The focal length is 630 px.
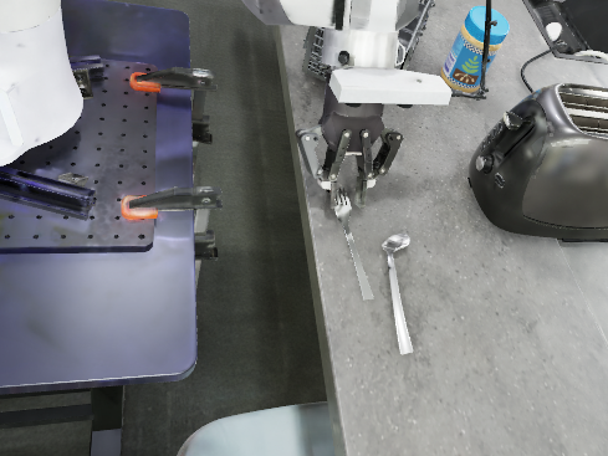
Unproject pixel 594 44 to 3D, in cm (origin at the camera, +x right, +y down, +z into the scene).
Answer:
(61.8, -39.0, 123.3)

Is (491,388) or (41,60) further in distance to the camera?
(491,388)

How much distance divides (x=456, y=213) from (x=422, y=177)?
2.95 inches

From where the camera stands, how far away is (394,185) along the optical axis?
0.88 metres

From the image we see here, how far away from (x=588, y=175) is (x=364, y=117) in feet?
1.02

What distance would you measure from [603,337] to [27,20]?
0.76 m

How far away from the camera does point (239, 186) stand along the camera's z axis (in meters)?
2.07

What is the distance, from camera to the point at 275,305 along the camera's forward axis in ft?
6.05

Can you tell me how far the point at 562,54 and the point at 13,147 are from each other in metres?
0.99

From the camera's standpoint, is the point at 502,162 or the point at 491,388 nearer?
the point at 491,388

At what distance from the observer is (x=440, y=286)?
2.594 ft

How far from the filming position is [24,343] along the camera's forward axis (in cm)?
65.3

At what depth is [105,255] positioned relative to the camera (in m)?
0.72

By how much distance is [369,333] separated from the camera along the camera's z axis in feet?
2.40

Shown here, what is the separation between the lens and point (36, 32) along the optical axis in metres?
0.63

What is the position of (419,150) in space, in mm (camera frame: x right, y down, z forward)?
(176, -117, 931)
